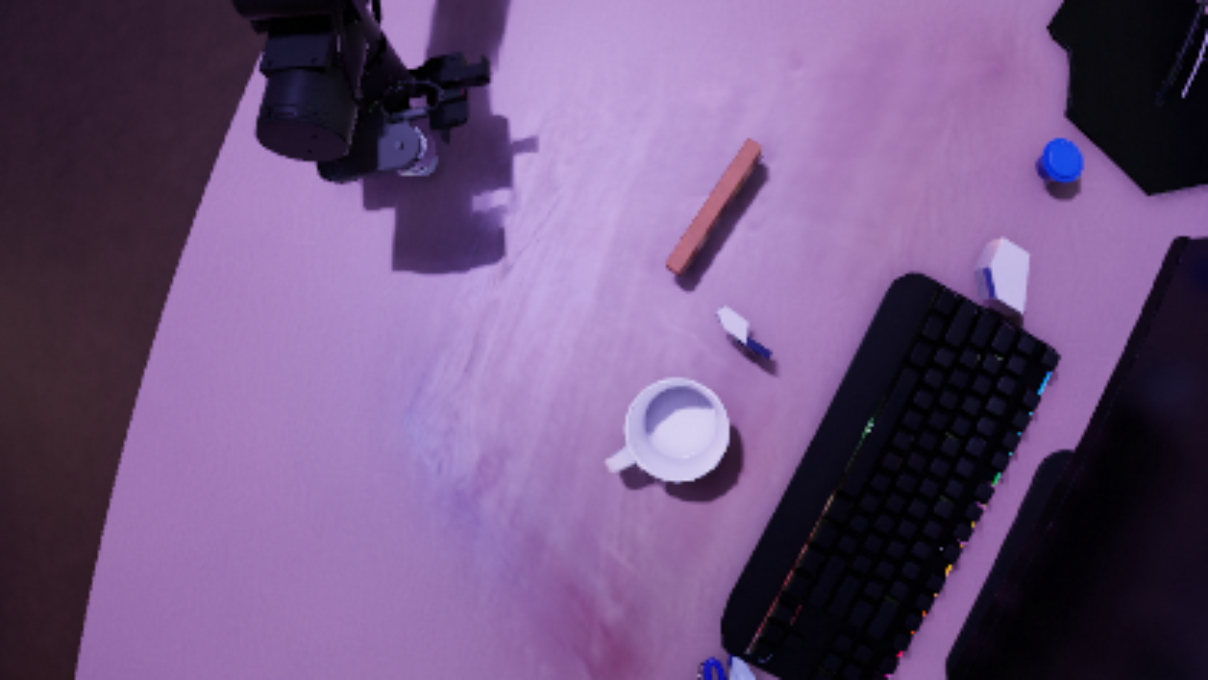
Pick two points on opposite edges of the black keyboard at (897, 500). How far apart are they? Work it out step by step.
True span ≈ 15.7 cm
Edge pixels: (804, 452), (971, 538)
Span in pixels = √((971 - 804)² + (538 - 452)²) = 188 px
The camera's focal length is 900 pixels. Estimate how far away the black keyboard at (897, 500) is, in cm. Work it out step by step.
Depth = focal length · true span / span in pixels = 900 · 15.7 / 188 = 75.2 cm
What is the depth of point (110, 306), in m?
1.564
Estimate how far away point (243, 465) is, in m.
0.794
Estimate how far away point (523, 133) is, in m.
0.736
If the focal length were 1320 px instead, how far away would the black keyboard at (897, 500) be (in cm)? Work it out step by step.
Depth = focal length · true span / span in pixels = 1320 · 15.7 / 188 = 110.2 cm
